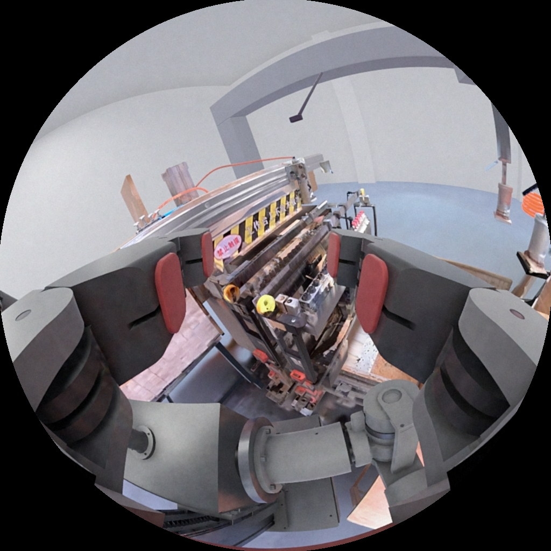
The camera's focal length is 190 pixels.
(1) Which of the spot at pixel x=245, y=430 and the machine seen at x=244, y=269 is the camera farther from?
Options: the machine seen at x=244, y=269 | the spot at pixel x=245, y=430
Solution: the machine seen at x=244, y=269
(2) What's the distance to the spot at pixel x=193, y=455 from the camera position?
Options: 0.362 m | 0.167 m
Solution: 0.167 m
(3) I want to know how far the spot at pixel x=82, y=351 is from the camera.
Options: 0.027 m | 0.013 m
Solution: 0.027 m
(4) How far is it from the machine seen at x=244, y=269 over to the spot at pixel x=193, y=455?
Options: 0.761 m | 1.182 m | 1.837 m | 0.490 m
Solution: 0.490 m
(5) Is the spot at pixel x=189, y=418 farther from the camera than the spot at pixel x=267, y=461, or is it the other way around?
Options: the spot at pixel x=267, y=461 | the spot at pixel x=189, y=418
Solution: the spot at pixel x=189, y=418
